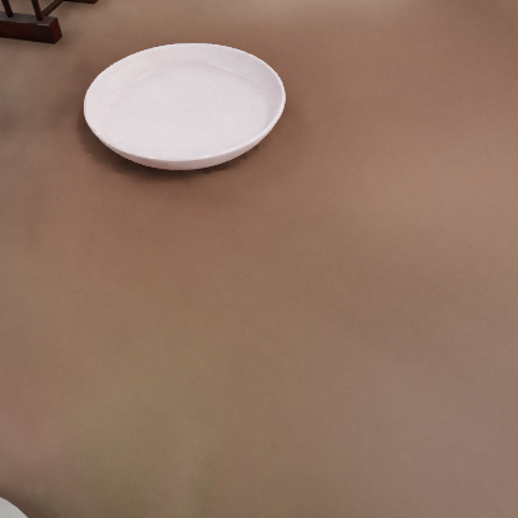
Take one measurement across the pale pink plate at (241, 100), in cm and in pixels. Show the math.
Physical span ≈ 18.1 cm
Edges: (83, 106), (284, 106)
Span in the image = 284 − 83 = 201 px
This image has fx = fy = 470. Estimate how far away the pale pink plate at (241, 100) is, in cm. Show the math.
Distance = focal length × physical span ÷ span in the image = 470 × 18.1 ÷ 201 = 42.3 cm
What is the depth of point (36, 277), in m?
0.33
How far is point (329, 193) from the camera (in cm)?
37.8
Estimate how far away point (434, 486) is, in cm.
24.0
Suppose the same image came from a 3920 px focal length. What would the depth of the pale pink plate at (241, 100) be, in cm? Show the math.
Distance = focal length × physical span ÷ span in the image = 3920 × 18.1 ÷ 201 = 353.0 cm
